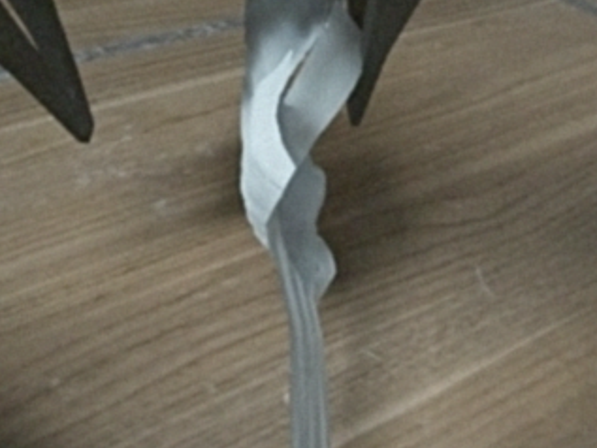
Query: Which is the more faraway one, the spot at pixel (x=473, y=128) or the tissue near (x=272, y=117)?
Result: spot at pixel (x=473, y=128)
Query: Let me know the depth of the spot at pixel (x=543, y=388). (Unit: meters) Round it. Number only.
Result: 0.16
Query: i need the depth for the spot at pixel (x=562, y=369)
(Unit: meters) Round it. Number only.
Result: 0.17
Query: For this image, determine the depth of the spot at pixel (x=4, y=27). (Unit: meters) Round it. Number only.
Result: 0.15
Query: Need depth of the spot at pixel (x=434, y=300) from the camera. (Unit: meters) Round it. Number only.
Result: 0.20
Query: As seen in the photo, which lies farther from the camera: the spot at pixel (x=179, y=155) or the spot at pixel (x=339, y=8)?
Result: spot at pixel (x=179, y=155)
